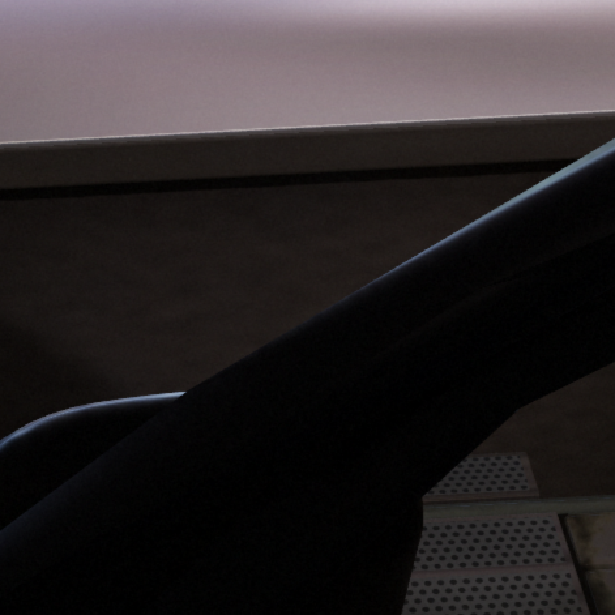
Operator: Straight-line distance, the surface at x=551, y=404 to the surface at x=331, y=268?
[1] 67 mm [2] 128 mm
Robot: [2]
Operator: How far are the surface at x=547, y=374 and the surface at x=515, y=611 from each other?
[1] 450 mm [2] 245 mm
Robot: [1]
Operator: Estimate how far from the lens the surface at x=421, y=223 is.
[1] 1082 mm [2] 2242 mm [3] 522 mm [4] 4645 mm
Robot: [3]
